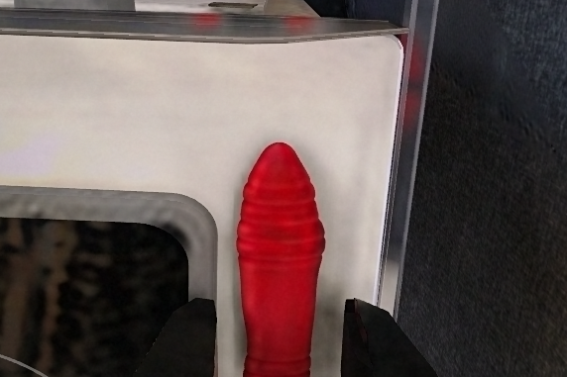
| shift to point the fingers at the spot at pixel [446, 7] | Right: 15.0 cm, up: 7.0 cm. |
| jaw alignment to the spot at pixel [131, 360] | Left: 4.4 cm, down: 1.5 cm. |
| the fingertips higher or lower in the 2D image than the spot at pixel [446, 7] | Lower. |
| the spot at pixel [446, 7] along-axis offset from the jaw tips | 35.9 cm. |
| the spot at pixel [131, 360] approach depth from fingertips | 1.0 cm. |
